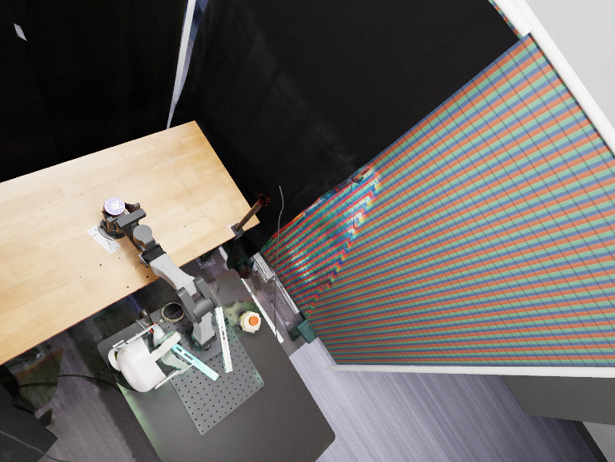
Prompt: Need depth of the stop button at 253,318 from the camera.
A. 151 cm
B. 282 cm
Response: A. 151 cm

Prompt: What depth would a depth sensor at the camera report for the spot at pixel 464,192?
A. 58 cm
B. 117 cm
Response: B. 117 cm

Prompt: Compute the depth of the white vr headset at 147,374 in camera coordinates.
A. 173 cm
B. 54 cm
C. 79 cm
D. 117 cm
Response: D. 117 cm

